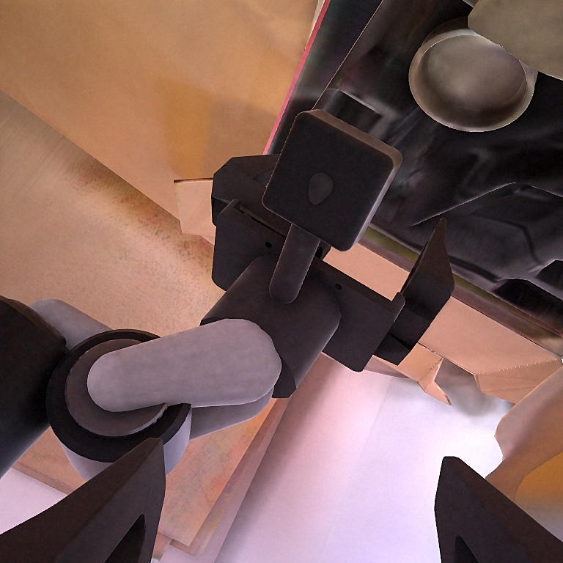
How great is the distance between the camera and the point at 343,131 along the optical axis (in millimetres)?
203

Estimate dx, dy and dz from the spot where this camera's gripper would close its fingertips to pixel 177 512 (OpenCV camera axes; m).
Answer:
(-0.208, 0.411, 0.958)

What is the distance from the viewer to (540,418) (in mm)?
150

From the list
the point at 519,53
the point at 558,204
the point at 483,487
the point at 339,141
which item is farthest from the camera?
the point at 558,204

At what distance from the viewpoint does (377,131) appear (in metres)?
0.427

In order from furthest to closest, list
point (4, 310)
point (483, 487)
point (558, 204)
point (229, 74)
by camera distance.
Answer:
1. point (229, 74)
2. point (558, 204)
3. point (4, 310)
4. point (483, 487)

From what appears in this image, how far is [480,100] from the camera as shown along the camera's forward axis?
0.388m

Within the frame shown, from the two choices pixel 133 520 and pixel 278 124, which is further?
pixel 278 124

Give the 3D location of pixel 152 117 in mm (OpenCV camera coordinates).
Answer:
(-158, -200, 670)

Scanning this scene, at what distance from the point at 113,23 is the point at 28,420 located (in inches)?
18.46

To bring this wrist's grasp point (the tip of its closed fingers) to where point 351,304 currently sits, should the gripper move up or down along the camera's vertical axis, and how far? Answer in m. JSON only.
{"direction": "up", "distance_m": 0.028}

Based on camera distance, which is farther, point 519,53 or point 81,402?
point 519,53

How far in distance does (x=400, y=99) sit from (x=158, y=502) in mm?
354

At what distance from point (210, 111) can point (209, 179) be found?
11.0cm

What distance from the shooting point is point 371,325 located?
0.270m

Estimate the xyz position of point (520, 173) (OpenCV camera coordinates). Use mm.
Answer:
(178, -80, 407)

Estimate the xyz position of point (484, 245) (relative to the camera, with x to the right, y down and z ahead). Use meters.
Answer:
(0.189, -0.034, 0.511)

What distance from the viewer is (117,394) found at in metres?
0.205

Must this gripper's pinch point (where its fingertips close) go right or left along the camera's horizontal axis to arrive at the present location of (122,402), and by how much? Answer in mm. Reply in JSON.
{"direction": "left", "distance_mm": 64}

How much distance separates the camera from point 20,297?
0.950 metres

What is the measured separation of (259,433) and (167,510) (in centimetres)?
25.1

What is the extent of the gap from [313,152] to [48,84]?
629 mm

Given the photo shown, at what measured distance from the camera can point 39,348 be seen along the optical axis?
0.225 metres

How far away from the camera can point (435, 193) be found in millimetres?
476

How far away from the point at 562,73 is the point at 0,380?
30.2 cm

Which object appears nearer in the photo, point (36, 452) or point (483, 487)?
point (483, 487)

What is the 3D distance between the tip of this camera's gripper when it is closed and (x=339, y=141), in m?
0.127
